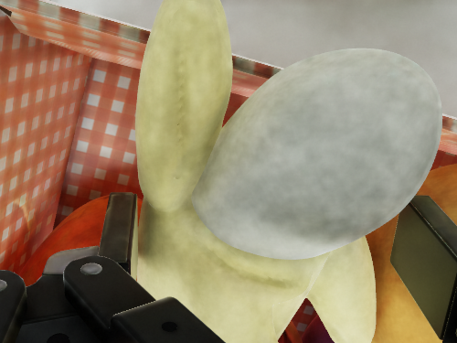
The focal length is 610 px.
Determine how far the end effector tips are from the point at [17, 103].
Answer:
9.1 centimeters
